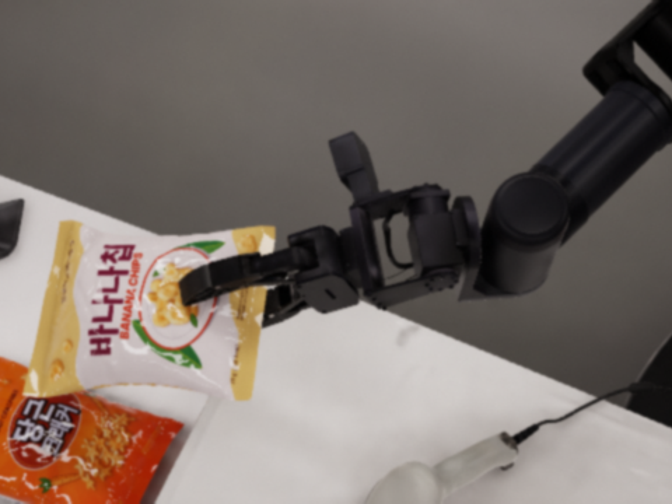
Q1. What is the depth value of the grey barcode scanner at (415, 478)?
A1. 10.1 feet

Q2. Which one's nearer, point (465, 335) or point (39, 235)?
A2. Point (39, 235)

Q3. distance camera the yellow snack bag at (115, 318)
A3. 10.0 feet

Q4. Q: distance between the grey barcode scanner at (415, 478) and the yellow snack bag at (115, 318)?
A4. 1.1 feet

Q5. Which one is more distant from the lens: point (427, 107) or point (520, 220)?
A5. Point (427, 107)

